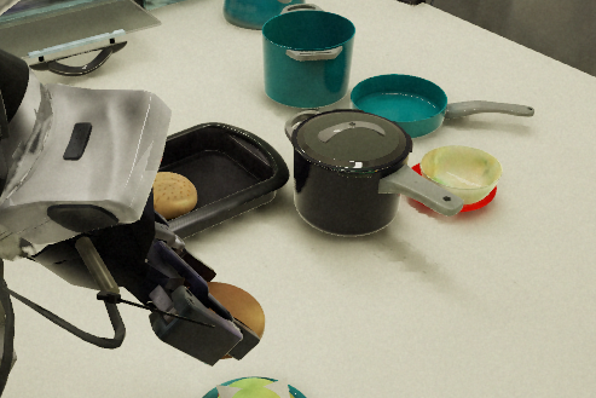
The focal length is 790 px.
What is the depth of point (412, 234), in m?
0.787
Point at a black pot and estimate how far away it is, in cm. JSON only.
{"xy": [327, 197], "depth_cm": 75.1}
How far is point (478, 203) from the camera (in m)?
0.803
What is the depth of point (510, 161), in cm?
87.9
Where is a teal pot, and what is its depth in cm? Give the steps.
Position in the image: (290, 67)
Edge pixels: (262, 56), (352, 56)
Apparent size = 352 - 262 = 90 px
Physical size ≈ 10.9 cm
Depth = focal length × physical size / apparent size = 790 × 10.9 / 90 = 95.7 cm
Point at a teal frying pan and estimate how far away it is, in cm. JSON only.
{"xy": [409, 94], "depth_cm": 98.9}
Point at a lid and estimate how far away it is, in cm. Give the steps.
Position in the image: (335, 133)
Edge pixels: (294, 142), (409, 142)
Apparent size = 409 - 294 = 115 px
Physical size ≈ 11.1 cm
Depth = focal length × physical size / apparent size = 790 × 11.1 / 115 = 76.3 cm
